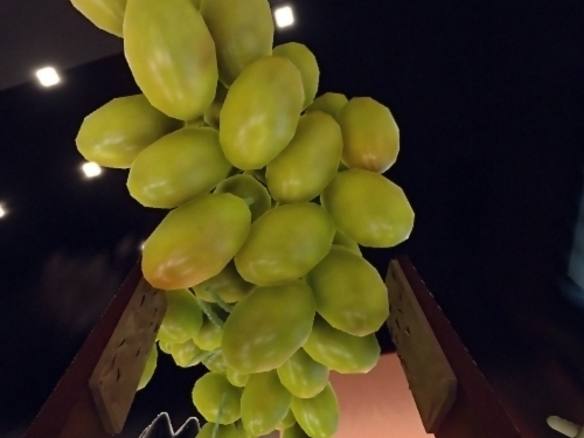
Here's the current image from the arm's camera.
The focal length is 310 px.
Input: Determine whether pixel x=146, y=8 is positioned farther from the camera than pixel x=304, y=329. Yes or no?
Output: no
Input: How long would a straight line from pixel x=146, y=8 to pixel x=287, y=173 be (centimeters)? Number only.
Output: 5.0
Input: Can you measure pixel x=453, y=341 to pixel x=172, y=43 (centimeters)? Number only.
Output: 9.5
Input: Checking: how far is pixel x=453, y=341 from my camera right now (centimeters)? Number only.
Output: 8.3
